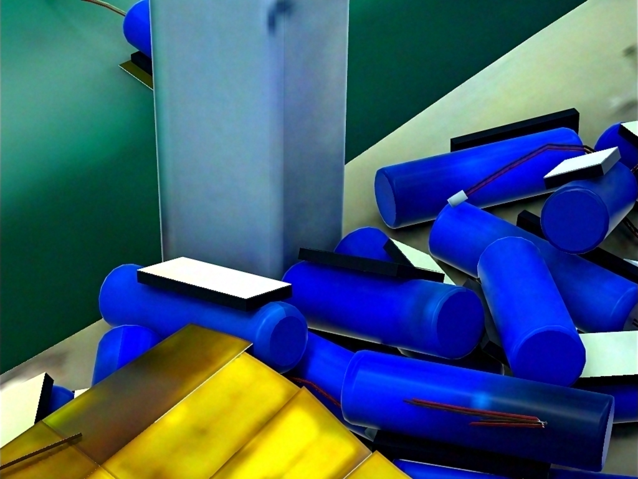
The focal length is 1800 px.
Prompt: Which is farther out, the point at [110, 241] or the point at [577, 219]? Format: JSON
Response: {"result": "point at [110, 241]"}

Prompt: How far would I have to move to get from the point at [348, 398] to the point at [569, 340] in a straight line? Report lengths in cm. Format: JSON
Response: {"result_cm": 5.8}

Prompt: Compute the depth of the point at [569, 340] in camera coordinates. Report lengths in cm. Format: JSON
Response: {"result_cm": 45.5}

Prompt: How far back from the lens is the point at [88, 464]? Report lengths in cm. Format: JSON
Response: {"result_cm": 44.4}

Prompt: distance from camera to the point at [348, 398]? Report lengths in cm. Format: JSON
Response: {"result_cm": 45.1}

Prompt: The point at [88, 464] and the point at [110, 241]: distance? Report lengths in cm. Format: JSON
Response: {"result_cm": 15.8}

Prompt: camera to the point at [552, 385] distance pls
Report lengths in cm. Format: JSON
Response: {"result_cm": 44.6}

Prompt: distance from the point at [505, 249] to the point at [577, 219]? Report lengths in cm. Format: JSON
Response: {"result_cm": 2.2}

